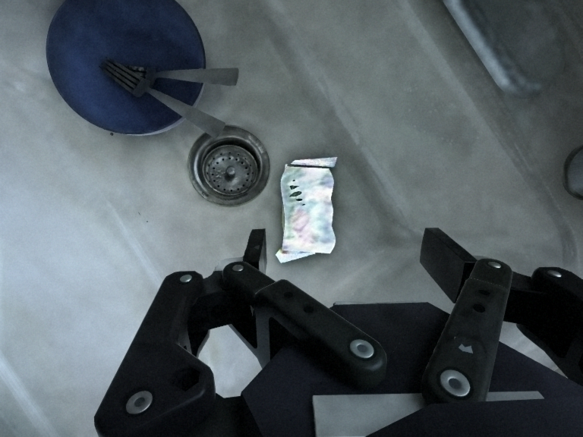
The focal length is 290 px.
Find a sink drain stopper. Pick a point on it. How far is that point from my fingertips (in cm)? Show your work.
Where the fingertips would meet: pixel (339, 235), depth ≈ 17.0 cm
Sink drain stopper: pixel (228, 159), depth ≈ 45.0 cm
Ahead = object depth − fingertip depth = 45.0 − 17.0 = 28.0 cm
Right of the fingertips ≈ -12.5 cm
Down from the fingertips ≈ -10.1 cm
Distance = √(ahead² + right² + down²) = √(28.0² + (-12.5)² + (-10.1)²) = 32.3 cm
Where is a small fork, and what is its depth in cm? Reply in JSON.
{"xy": [196, 76], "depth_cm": 33.8}
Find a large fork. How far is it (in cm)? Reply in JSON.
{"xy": [195, 117], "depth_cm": 32.9}
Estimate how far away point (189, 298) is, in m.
0.097
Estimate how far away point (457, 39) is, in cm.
22.5
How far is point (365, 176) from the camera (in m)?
0.409
